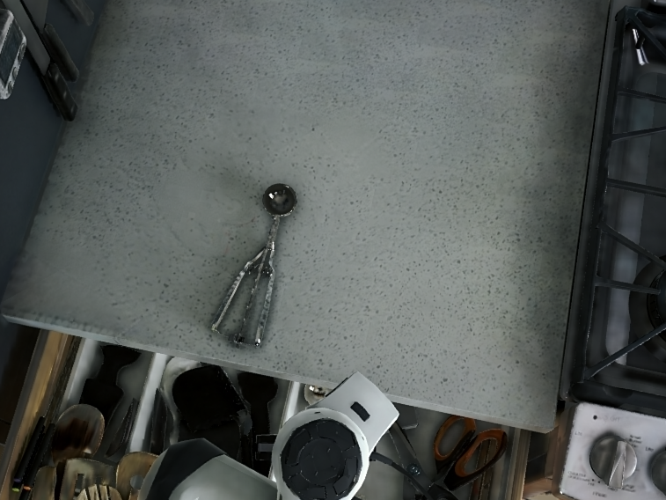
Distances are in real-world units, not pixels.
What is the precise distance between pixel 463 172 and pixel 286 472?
0.53m

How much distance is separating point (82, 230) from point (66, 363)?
213mm

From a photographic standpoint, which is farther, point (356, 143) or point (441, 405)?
point (356, 143)

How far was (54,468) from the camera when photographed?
1.11m

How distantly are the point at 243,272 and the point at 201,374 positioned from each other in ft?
0.64

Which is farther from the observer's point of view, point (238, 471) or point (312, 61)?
point (312, 61)

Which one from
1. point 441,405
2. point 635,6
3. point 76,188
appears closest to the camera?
point 441,405

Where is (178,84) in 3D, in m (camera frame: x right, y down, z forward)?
(-0.202, -0.215, 1.187)

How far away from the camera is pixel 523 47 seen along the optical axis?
1211 millimetres

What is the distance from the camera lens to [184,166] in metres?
1.15

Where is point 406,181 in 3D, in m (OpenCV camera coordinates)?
(0.092, -0.086, 1.147)

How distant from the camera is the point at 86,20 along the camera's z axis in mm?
1124

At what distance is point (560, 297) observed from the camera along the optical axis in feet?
3.61

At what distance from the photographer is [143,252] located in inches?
43.83

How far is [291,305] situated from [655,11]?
61.3 cm

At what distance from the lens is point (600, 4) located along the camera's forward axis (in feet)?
4.04

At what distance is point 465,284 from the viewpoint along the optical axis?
1.10 meters
